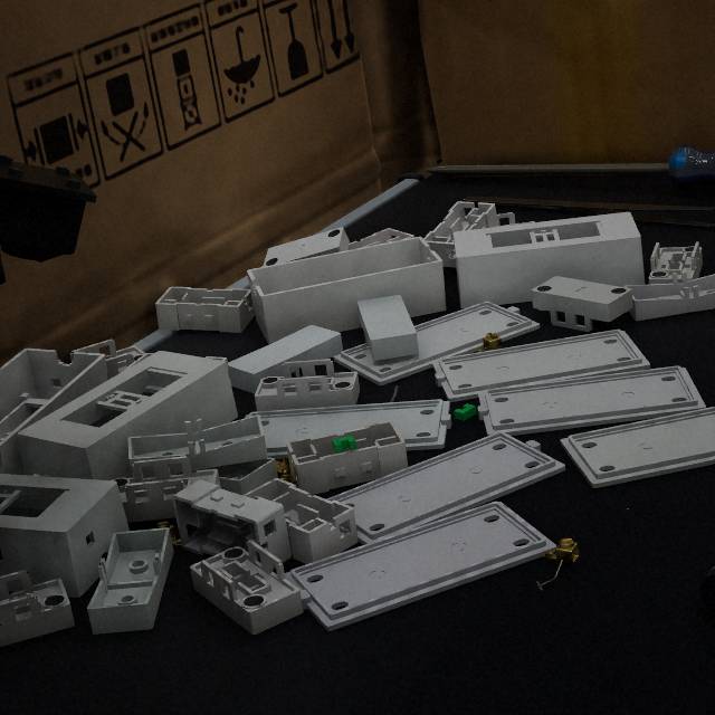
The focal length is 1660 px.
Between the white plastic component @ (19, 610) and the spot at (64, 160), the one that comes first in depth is the white plastic component @ (19, 610).
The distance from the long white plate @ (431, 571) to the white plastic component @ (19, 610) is 124 mm.
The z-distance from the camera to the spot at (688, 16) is 781 mm.
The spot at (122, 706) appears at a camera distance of 456 mm.
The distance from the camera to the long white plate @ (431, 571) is 498 mm.
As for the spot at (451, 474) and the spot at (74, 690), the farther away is the spot at (451, 474).
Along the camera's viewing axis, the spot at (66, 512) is 518 mm out.
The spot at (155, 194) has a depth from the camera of 719 mm.
